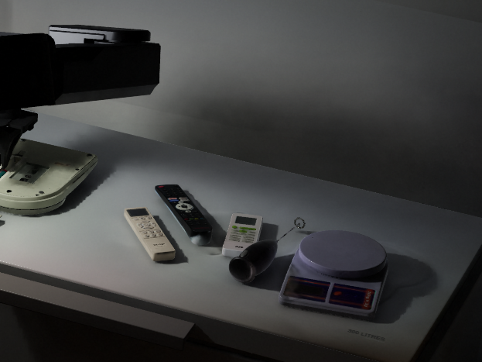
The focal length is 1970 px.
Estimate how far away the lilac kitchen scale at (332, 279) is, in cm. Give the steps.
True size ≈ 15.9 cm
Opposite edges: (290, 264), (385, 280)
Apparent size = √((385 - 290)² + (280 - 264)²) = 96 px
Distance from the camera = focal length × true size / apparent size = 1970 × 15.9 / 96 = 326.3 cm
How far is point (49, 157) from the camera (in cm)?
348.2
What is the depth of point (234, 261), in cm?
320.0
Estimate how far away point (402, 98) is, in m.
3.66
